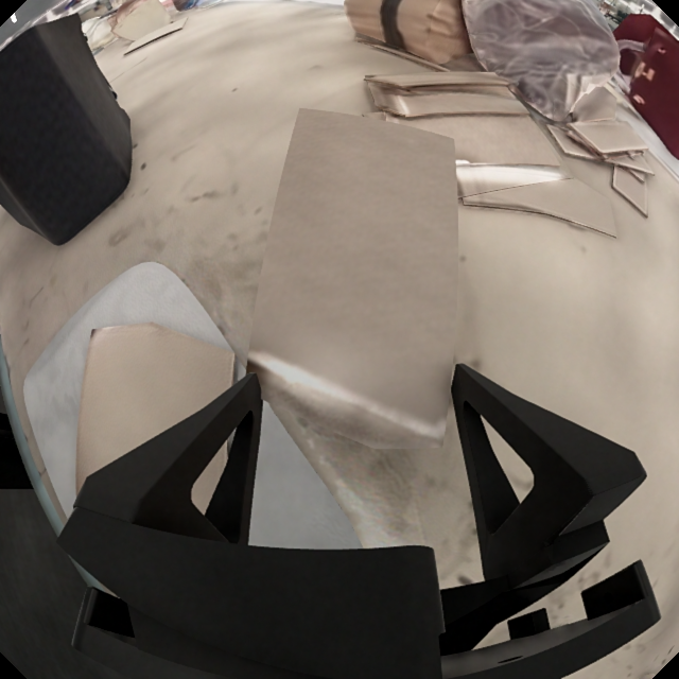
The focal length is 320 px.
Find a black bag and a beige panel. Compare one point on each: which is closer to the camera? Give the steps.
Black bag: at (57, 198), depth ≈ 21.2 cm
Beige panel: at (379, 240), depth ≈ 14.0 cm
Compare the depths: 14.0 < 21.2
Answer: beige panel
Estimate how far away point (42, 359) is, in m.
0.211
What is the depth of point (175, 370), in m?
0.195
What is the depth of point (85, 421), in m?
0.182
